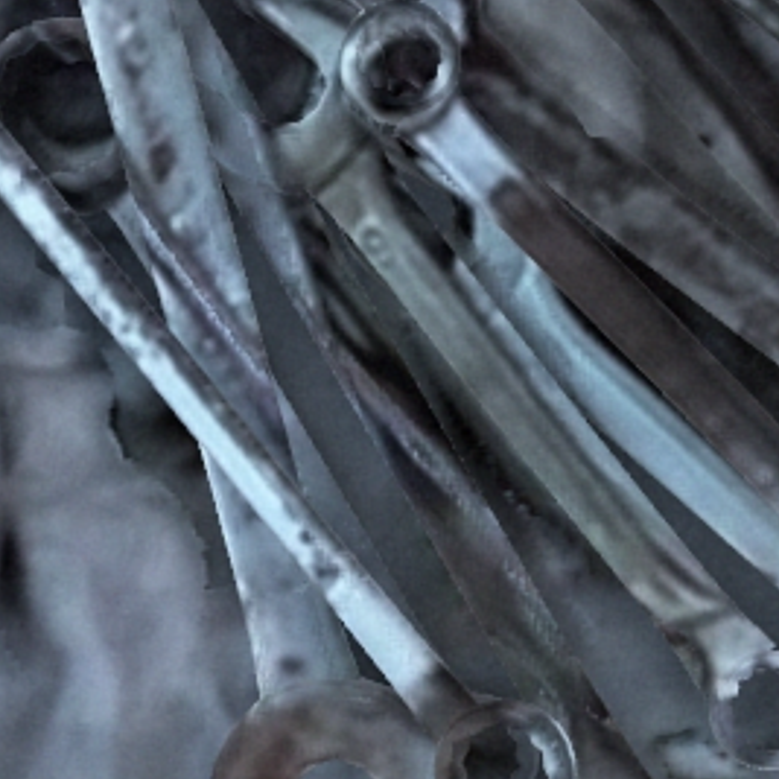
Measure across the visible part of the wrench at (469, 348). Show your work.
Actual size ≈ 12.2 cm
Edges: (306, 116), (764, 770)
Apparent size = √((764 - 306)² + (770 - 116)²) = 798 px
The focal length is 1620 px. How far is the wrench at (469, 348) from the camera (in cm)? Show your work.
Depth = focal length × actual size / apparent size = 1620 × 12.2 / 798 = 24.8 cm
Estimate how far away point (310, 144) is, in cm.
25.1
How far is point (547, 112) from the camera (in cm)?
25.7
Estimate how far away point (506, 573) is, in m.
0.251
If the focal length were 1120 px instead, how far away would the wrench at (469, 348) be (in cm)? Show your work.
Depth = focal length × actual size / apparent size = 1120 × 12.2 / 798 = 17.1 cm
